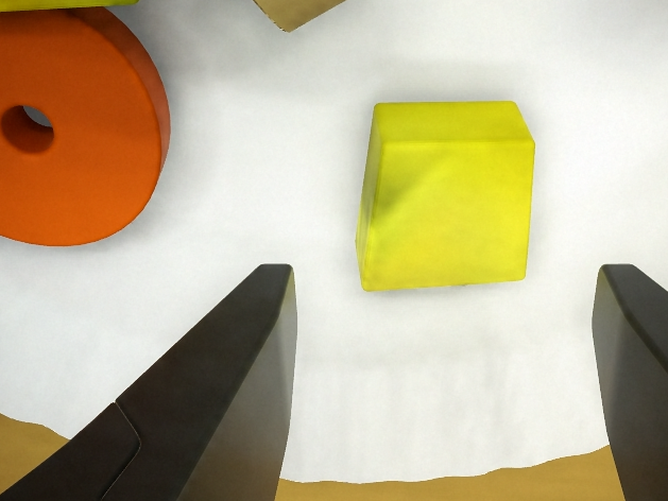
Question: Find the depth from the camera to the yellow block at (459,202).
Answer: about 0.137 m

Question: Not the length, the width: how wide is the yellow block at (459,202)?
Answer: about 0.027 m

